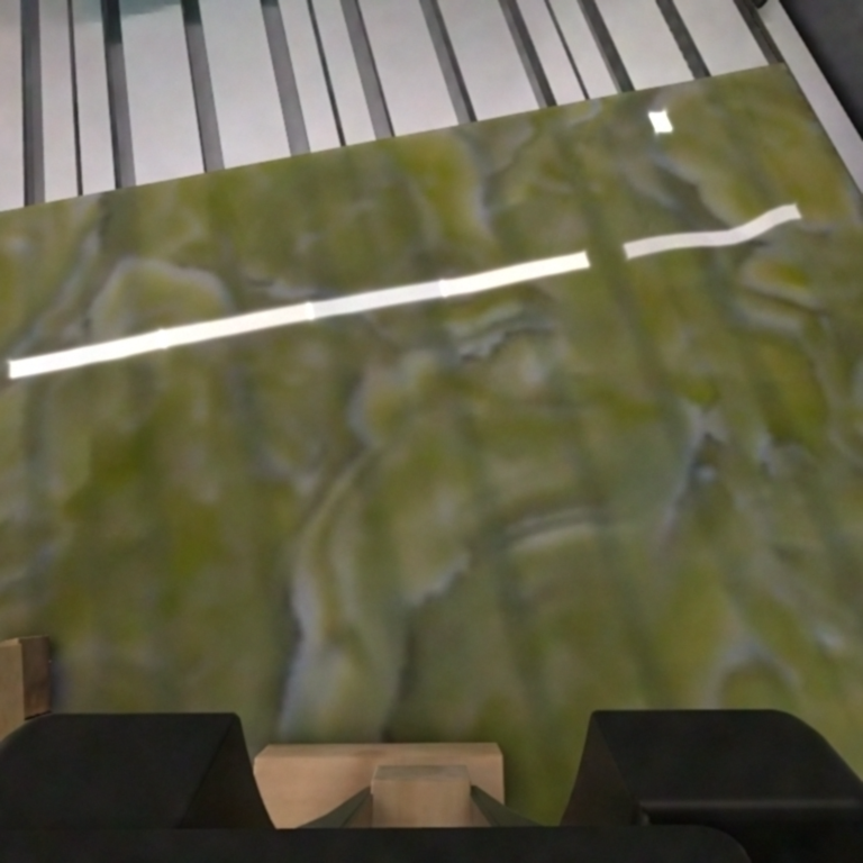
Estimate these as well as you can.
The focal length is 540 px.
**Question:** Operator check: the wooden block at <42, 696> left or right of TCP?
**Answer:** Left.

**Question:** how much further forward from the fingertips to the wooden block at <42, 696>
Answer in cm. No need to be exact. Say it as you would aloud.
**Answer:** Four centimetres.

